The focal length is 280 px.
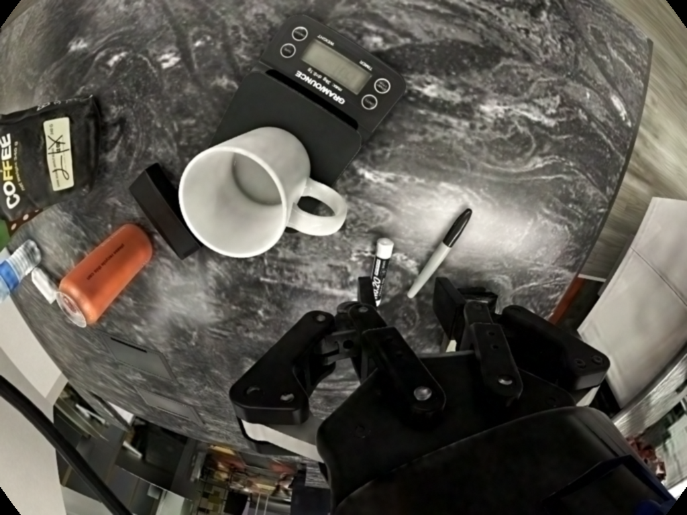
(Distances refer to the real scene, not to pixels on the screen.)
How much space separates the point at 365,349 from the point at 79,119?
0.391 meters

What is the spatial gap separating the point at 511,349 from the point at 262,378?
0.113m

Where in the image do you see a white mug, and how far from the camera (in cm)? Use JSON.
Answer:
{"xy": [237, 205], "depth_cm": 24.5}

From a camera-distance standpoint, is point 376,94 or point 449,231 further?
point 449,231

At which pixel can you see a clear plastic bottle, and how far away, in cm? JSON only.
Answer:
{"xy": [29, 260], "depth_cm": 34.7}

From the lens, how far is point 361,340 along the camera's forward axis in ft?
0.341

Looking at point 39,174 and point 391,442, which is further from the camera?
point 39,174

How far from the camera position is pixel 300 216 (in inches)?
7.45

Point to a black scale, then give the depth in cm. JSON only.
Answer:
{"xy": [323, 70], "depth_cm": 21.8}

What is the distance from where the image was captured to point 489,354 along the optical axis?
0.266 feet

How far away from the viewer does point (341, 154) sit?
24.6 cm

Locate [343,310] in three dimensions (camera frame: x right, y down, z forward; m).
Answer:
(0.000, 0.025, 0.133)

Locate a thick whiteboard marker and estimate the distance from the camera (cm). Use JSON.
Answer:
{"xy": [383, 247], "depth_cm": 31.0}

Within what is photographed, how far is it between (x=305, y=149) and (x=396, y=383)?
22.0cm

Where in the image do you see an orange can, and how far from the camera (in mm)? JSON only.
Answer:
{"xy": [86, 284], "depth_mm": 225}

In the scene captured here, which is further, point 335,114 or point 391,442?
point 335,114

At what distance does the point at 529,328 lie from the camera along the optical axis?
0.102 metres

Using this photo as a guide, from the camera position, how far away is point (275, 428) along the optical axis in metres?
0.071

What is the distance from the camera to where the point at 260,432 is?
0.073 metres

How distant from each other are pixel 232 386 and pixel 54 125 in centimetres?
36.6

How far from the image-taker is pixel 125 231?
0.306m

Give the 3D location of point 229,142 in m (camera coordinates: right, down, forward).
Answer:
(-0.074, -0.075, 0.164)
